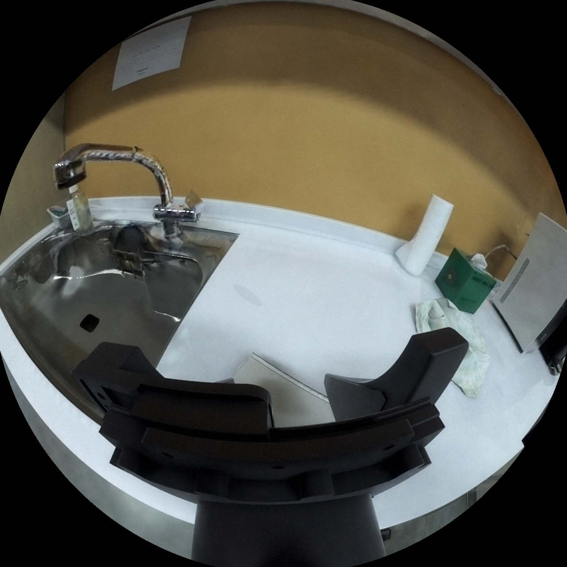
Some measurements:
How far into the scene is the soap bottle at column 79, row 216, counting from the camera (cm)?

Approximately 38.7 centimetres

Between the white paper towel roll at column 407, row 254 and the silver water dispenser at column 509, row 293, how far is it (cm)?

Approximately 44.0 centimetres

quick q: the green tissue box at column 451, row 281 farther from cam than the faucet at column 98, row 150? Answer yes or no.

Yes

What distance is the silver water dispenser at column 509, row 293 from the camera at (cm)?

Approximately 35.5 centimetres

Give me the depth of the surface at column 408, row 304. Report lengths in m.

Approximately 0.360 metres

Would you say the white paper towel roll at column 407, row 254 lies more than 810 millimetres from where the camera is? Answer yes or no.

No

